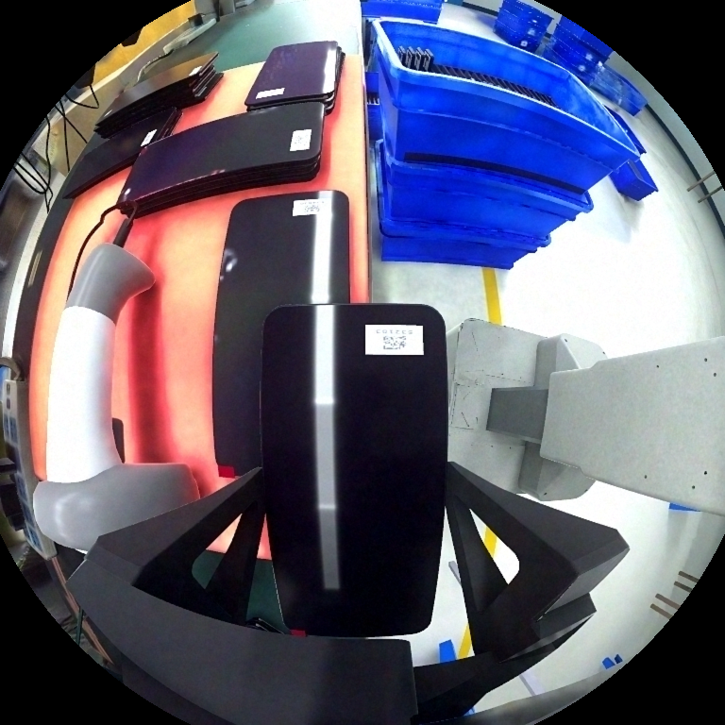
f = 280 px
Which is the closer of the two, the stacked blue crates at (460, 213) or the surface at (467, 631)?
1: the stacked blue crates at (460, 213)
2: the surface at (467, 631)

1

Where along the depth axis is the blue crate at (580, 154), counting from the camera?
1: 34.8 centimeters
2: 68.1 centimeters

1

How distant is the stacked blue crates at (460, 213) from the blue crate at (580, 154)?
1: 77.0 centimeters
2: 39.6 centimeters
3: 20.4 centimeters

2

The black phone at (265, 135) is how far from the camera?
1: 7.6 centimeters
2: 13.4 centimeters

2

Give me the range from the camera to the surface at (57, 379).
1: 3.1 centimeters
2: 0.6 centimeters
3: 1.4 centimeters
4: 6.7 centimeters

4

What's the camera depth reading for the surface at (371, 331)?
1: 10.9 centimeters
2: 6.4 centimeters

1

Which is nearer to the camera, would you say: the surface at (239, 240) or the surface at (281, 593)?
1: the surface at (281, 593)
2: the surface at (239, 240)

1

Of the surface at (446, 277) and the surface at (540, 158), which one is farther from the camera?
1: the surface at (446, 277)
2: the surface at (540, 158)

1

